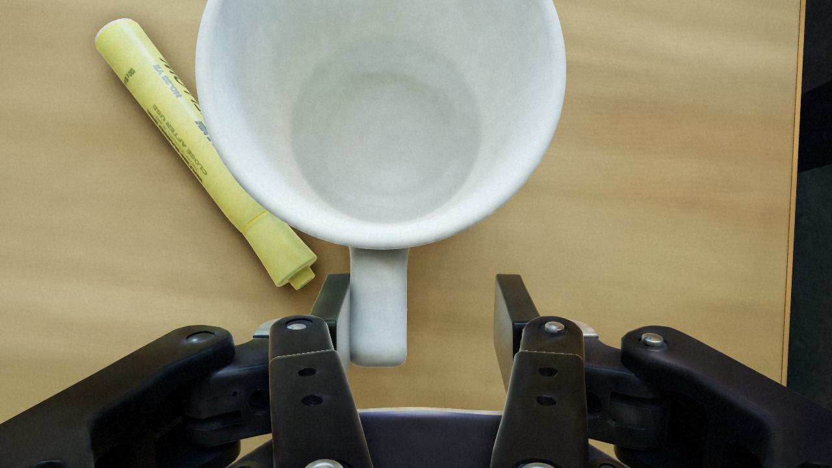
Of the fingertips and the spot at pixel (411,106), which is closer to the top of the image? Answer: The spot at pixel (411,106)
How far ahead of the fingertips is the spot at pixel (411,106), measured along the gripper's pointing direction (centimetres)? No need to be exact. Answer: Around 8 cm
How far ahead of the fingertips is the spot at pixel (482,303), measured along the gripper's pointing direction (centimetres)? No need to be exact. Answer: Around 6 cm
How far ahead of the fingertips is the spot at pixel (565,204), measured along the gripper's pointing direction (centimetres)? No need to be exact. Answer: Around 8 cm
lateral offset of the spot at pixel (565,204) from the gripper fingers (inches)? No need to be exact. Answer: Right: 2 in
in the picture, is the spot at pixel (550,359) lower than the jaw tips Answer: Yes
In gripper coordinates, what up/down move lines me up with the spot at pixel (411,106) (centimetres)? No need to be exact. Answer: Up: 5 cm
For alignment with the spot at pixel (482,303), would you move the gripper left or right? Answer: Right
